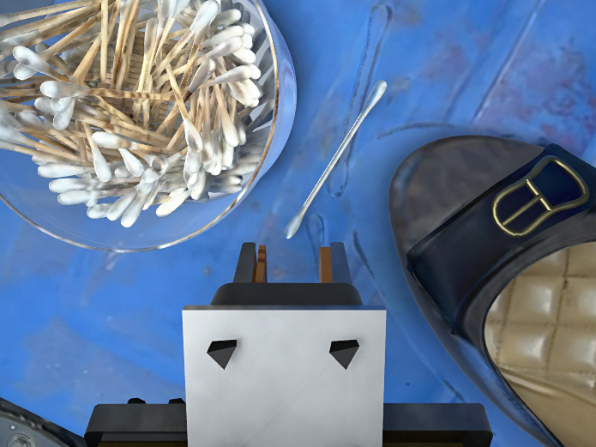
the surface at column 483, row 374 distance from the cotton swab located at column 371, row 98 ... 4.2in.
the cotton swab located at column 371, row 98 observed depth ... 8.3in.
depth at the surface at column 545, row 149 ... 7.7in.
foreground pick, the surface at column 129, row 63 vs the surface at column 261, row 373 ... The surface at column 261, row 373.
